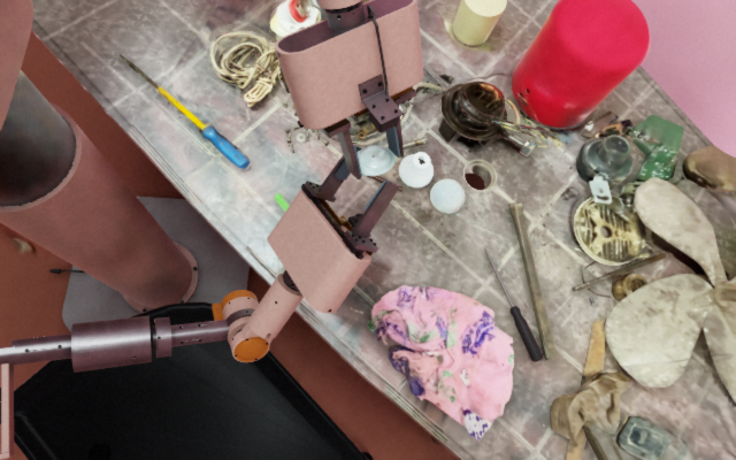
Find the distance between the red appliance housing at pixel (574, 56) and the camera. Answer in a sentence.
It's 30.4 inches away.

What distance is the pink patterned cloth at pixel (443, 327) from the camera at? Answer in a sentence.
It's about 30.4 inches away.

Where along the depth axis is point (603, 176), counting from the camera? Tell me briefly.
Somewhere near 34.5 inches.

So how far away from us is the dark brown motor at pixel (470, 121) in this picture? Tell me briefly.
About 32.5 inches from the camera.

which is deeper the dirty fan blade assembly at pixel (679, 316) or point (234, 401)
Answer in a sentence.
The farther one is point (234, 401).

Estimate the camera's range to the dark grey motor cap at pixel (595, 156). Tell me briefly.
About 34.8 inches from the camera.

